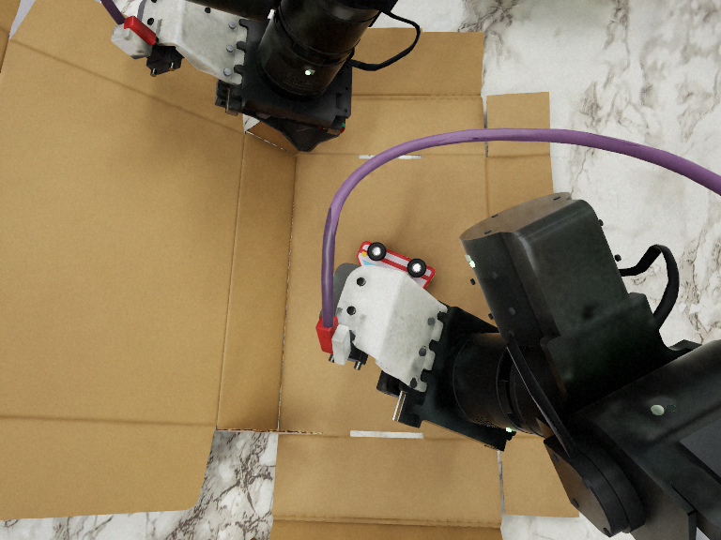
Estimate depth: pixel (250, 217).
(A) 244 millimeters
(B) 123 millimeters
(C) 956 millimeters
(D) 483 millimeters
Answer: D
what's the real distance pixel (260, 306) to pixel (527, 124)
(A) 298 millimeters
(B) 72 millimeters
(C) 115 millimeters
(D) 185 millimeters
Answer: A
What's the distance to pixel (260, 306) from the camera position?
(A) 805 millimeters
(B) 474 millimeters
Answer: B
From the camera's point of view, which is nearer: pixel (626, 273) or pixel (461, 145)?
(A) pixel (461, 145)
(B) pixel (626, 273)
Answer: B
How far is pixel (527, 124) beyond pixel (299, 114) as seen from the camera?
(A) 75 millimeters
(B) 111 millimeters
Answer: B
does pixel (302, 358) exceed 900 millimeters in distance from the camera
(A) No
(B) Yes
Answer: A
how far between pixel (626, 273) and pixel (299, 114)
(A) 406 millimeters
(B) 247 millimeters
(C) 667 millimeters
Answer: B
